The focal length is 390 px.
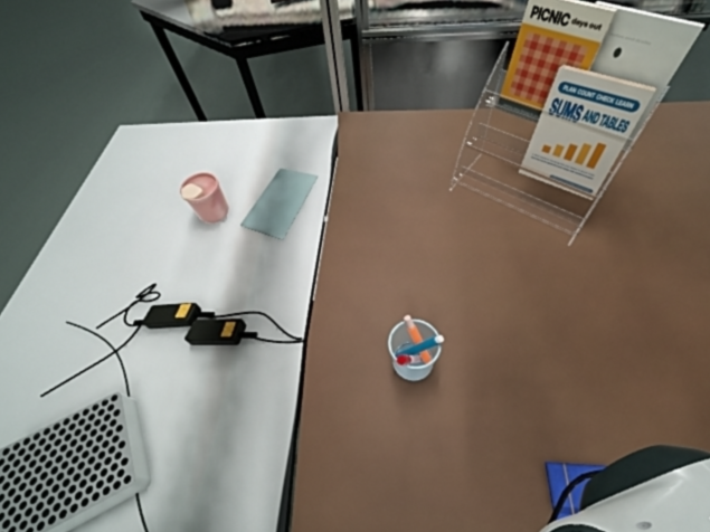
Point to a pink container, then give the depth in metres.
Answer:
[208,202], 0.964 metres

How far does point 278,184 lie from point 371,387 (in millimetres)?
613

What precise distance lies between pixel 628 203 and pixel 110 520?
1.265m

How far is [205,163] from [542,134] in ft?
2.984

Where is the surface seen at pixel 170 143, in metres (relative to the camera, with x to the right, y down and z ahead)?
(-0.580, -0.385, 1.232)

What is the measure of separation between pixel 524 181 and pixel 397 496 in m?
0.791

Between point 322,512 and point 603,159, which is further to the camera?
point 603,159

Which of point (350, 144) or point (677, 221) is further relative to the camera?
point (350, 144)

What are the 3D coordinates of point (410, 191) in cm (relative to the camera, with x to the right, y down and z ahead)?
(14.7, -19.5, 102.6)

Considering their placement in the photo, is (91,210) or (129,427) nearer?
(129,427)

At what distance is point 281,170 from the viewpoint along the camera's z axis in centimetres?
111.4

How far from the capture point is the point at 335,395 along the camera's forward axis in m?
0.761

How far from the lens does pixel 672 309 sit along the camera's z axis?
79.0 cm

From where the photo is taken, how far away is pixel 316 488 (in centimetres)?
67.7

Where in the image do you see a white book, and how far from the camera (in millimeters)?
(637, 43), 687 millimeters

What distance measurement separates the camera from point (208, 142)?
1217 mm

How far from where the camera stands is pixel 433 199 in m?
1.005

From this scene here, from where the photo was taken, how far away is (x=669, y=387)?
712mm

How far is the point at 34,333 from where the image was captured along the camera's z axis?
0.903 meters

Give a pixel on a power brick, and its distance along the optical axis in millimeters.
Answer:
[229, 336], 817 millimeters

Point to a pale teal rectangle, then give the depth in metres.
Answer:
(284,197), 1.057 metres
